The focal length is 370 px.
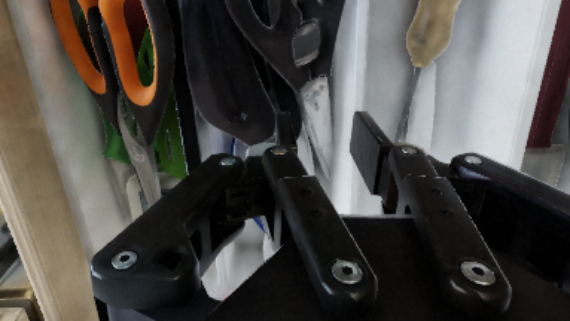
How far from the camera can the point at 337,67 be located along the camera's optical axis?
0.241 m

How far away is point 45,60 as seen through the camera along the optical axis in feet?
0.643

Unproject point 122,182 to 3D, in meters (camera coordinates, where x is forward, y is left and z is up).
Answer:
(0.278, 0.129, -0.015)

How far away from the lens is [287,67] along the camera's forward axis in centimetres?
20.2

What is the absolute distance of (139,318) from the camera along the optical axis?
8.1cm

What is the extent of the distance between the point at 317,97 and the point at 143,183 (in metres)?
0.135

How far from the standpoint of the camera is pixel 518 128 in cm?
23.4

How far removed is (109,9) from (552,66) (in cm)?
27.5

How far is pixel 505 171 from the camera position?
123 mm

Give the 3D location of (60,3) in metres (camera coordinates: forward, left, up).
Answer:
(0.194, 0.136, 0.094)

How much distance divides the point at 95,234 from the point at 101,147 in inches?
2.47

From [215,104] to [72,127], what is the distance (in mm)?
105

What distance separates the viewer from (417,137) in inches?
10.74

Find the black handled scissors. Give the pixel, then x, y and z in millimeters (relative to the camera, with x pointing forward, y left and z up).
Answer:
(276, 49), at (190, 7, 60)

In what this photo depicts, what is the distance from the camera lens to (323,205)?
0.096 m
